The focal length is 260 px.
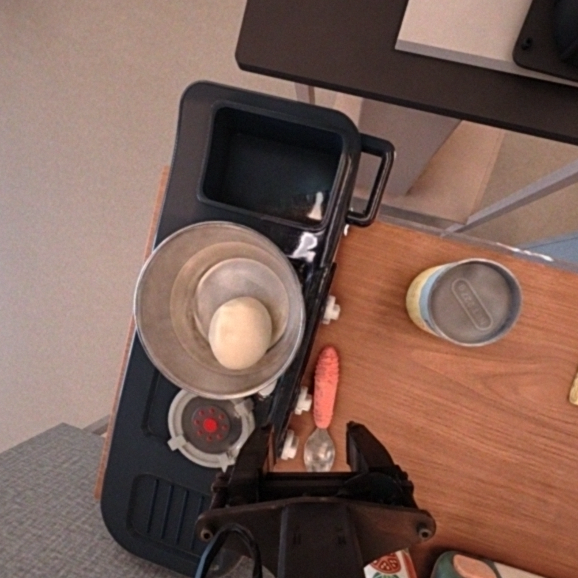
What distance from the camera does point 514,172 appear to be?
2.881 feet

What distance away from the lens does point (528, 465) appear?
222mm

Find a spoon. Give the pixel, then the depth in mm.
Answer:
(324, 377), 239 mm

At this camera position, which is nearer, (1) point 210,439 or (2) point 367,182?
(1) point 210,439

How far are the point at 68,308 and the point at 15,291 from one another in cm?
26.4

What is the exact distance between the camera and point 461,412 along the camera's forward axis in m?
0.233

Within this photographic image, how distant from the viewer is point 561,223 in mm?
850

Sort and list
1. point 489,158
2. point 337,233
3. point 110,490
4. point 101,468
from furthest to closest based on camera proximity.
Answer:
point 489,158
point 101,468
point 110,490
point 337,233

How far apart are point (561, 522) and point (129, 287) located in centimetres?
129.0

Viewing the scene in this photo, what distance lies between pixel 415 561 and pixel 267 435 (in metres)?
0.264

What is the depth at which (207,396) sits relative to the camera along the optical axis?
171mm

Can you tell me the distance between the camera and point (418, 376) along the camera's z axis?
24.1cm

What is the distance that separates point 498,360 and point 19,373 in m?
1.719

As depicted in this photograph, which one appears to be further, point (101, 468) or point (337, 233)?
point (101, 468)

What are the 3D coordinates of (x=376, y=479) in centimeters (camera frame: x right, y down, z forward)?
(4.0, 8.8, 10.7)

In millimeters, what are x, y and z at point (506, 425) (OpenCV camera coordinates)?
(212, 134, 227)

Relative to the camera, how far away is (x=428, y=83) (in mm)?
253

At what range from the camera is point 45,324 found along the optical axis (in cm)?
115.2
